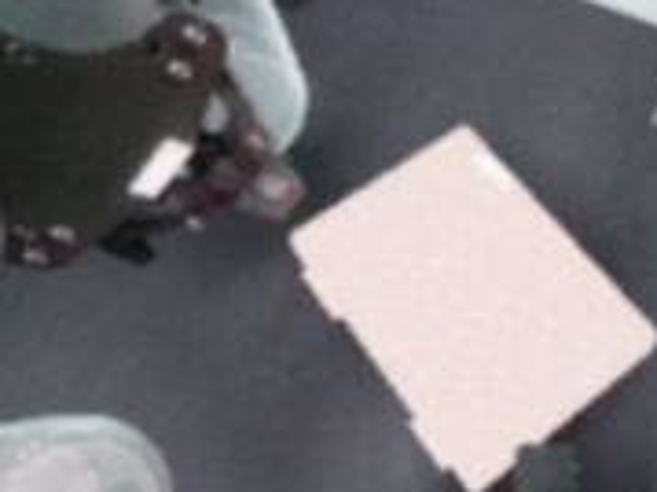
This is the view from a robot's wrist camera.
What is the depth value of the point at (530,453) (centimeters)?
15.2

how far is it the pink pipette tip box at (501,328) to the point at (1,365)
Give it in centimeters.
22.1

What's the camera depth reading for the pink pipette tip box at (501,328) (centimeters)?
19.3

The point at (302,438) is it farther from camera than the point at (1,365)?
No

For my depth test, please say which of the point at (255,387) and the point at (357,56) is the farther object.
point at (357,56)

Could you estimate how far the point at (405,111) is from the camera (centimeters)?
31.2

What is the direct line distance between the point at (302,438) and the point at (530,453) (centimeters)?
12.0

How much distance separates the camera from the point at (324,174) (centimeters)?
30.7

